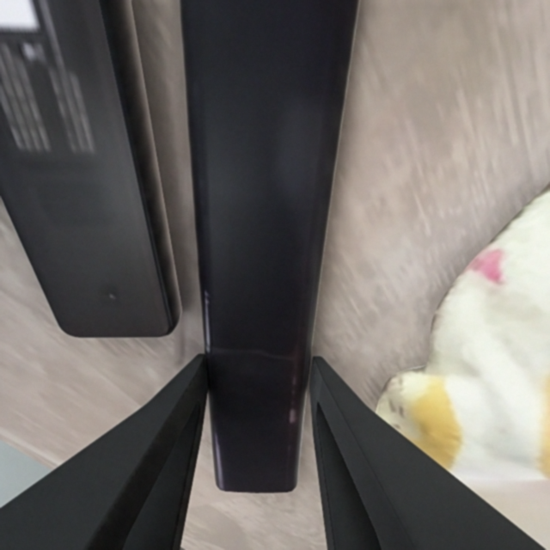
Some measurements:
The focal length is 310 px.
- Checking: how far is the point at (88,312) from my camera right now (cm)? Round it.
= 8
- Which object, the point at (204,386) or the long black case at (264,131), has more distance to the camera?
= point at (204,386)
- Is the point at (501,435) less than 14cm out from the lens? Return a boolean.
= True
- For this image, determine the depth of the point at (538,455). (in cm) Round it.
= 7
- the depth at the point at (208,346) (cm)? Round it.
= 10
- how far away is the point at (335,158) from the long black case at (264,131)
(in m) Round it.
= 0.02
